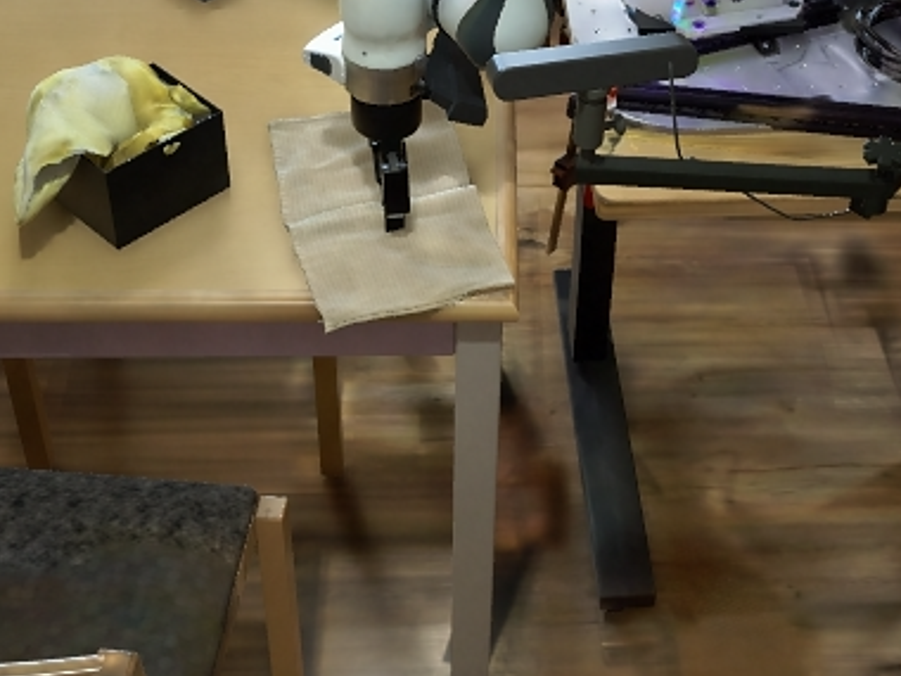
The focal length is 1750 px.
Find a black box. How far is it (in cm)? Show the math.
Location: (88, 195)
Endpoints: (104, 239), (207, 99)
Span in the image = √((207 - 104)² + (239 - 99)²) = 174 px
Physical span ≈ 18.4 cm
Depth = focal length × physical span / span in the image = 1750 × 18.4 / 174 = 185.1 cm
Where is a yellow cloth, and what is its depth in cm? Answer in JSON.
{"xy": [81, 117], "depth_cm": 183.0}
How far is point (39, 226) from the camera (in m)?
1.888
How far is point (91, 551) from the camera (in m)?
1.922
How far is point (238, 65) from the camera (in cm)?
213.0
